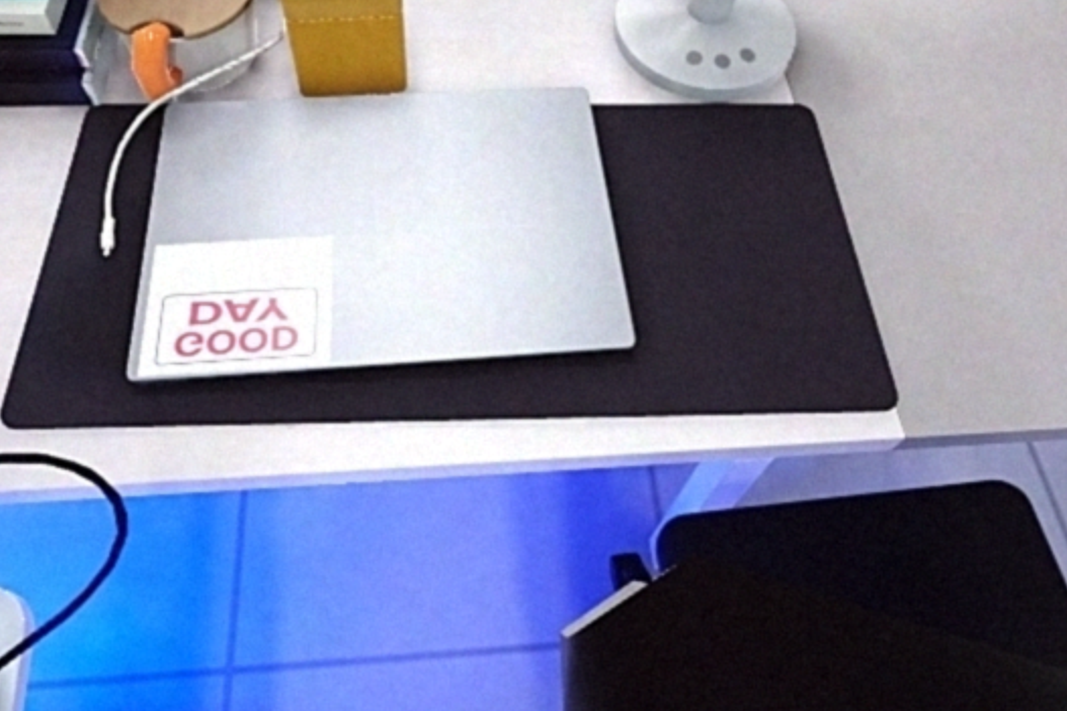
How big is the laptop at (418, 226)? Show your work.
Real size ≈ 33.8 cm
Edge pixels: (145, 245), (611, 213)
Size in pixels = √((611 - 145)² + (245 - 213)²) = 467 px
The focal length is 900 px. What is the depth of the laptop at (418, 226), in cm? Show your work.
Depth = focal length · real size / size in pixels = 900 · 33.8 / 467 = 65.1 cm
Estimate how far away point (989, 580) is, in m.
0.81
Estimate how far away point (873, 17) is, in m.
0.84
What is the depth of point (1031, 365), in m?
0.64
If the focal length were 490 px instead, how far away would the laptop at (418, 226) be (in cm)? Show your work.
Depth = focal length · real size / size in pixels = 490 · 33.8 / 467 = 35.5 cm
